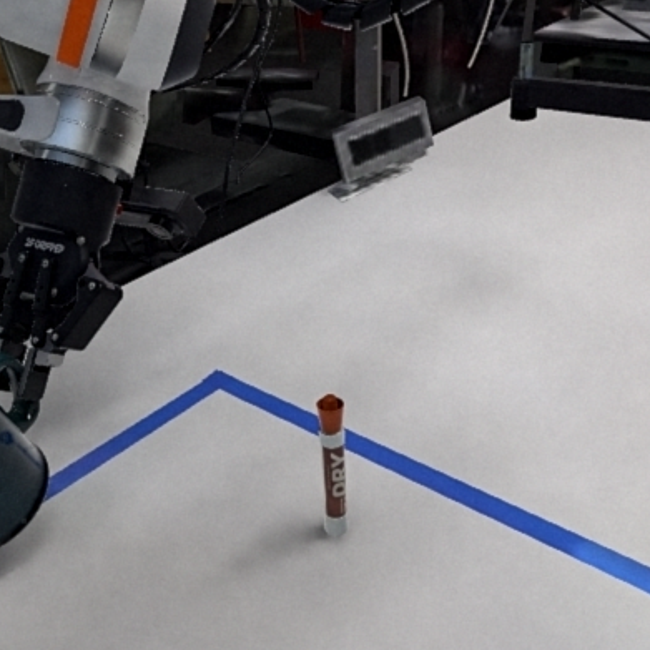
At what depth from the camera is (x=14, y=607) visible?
558 millimetres

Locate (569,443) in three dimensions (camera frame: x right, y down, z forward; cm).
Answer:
(20.8, 10.0, 69.7)

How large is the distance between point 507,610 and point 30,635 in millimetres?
320

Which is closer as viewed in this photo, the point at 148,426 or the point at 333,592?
the point at 333,592

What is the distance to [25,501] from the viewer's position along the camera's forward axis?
0.560 meters

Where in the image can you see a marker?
(331, 469)

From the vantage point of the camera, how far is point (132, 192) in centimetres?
63.0

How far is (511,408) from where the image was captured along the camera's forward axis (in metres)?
0.743

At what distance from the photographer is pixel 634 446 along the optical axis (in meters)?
0.691

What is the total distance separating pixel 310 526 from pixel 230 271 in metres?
0.467

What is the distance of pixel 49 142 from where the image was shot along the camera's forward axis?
0.568 meters

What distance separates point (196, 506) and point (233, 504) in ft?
0.096

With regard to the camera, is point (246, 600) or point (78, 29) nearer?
point (78, 29)

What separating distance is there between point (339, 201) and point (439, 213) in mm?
155

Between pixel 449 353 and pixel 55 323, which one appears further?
pixel 449 353

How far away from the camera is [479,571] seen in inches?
22.71

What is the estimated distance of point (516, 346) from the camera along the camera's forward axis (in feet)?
2.741

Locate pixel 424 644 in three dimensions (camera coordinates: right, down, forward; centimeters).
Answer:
(6.4, 20.5, 52.5)
